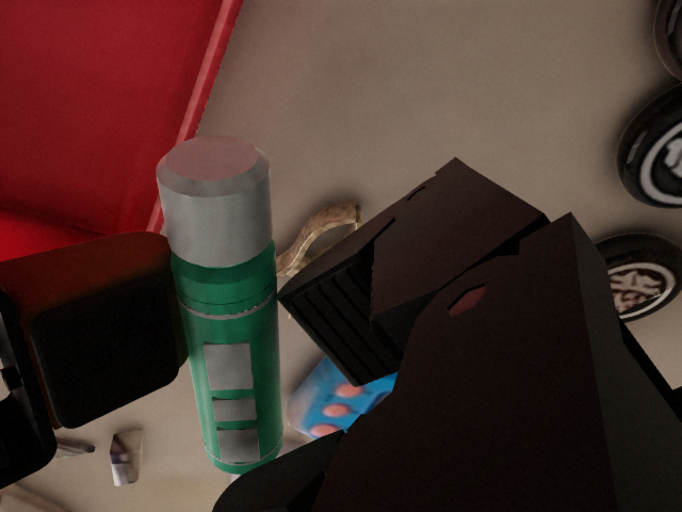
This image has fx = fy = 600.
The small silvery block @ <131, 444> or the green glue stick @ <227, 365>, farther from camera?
the small silvery block
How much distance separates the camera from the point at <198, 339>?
4.3 inches
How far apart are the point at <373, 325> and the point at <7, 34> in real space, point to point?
5.2 inches
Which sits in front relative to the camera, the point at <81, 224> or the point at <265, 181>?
the point at <265, 181>
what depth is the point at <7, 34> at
5.8 inches
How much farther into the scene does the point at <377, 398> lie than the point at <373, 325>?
7.5 inches
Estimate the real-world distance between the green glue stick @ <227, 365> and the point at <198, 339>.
0.3 inches
